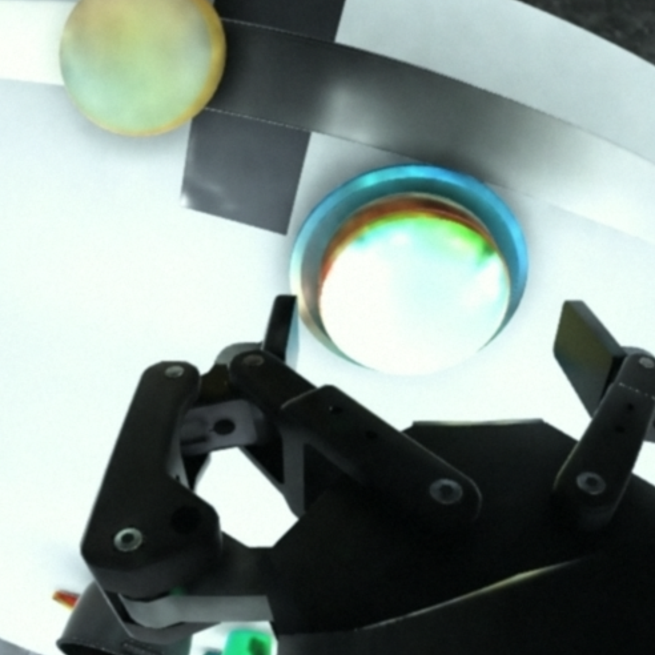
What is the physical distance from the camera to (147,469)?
0.269 ft

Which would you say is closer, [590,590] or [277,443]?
[590,590]

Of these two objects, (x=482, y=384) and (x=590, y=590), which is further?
(x=482, y=384)

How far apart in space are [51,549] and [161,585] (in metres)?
0.414

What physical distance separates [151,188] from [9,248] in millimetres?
87

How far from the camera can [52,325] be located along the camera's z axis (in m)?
0.233

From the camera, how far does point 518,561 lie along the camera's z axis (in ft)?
0.221

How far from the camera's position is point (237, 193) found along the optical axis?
0.630ft

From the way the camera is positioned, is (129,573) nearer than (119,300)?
Yes

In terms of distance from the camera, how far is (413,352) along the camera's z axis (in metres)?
0.192

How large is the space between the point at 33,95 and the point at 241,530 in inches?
11.53

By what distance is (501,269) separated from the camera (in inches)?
6.75

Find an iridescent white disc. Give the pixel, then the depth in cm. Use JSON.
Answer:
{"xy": [382, 308], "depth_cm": 18.1}

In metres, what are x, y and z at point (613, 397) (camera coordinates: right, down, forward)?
(0.060, 0.015, 0.093)

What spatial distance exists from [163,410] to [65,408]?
21.1cm

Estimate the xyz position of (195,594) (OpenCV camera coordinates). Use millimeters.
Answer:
(-21, 43, 70)

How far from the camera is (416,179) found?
172 millimetres

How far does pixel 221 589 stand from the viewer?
71 mm
